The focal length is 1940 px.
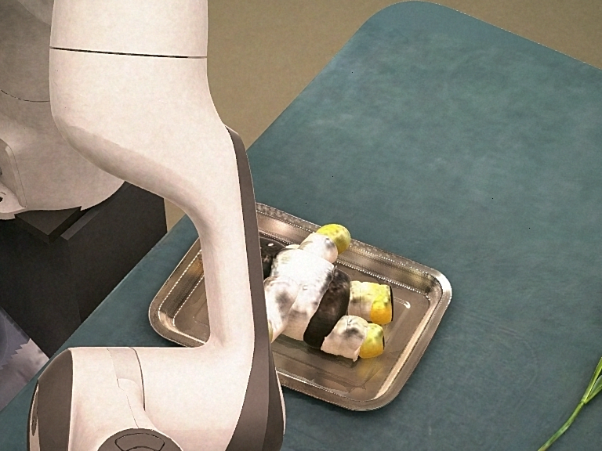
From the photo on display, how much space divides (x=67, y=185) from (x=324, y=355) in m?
0.317

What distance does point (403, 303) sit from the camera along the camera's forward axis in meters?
1.852

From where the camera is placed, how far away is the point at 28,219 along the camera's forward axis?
1920mm

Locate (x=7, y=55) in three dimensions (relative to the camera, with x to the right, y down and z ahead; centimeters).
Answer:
(-27.3, -15.8, 180.1)

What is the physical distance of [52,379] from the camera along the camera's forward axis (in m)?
1.359

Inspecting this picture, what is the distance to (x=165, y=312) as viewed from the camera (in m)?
1.839

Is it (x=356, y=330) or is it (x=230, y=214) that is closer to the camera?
(x=230, y=214)

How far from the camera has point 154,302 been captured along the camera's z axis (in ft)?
6.037

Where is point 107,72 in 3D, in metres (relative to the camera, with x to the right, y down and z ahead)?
(-0.131, -0.104, 1.312)

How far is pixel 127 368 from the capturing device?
136.4 centimetres

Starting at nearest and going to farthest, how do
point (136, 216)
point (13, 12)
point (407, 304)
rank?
point (13, 12)
point (407, 304)
point (136, 216)

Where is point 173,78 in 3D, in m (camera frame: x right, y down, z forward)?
(-0.087, -0.100, 1.324)

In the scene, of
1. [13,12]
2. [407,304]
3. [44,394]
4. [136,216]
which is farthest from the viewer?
[136,216]

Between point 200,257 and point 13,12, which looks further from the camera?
point 200,257

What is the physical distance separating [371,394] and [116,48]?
578 mm

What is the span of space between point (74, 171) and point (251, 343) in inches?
22.44

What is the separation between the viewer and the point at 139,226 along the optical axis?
202.3 cm

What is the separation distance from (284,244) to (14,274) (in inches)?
12.63

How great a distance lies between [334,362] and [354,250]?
130 millimetres

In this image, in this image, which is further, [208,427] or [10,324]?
[10,324]

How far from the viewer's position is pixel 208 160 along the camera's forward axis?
1351 millimetres

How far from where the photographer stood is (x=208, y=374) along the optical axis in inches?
54.25

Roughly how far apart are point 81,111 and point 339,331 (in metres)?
0.519
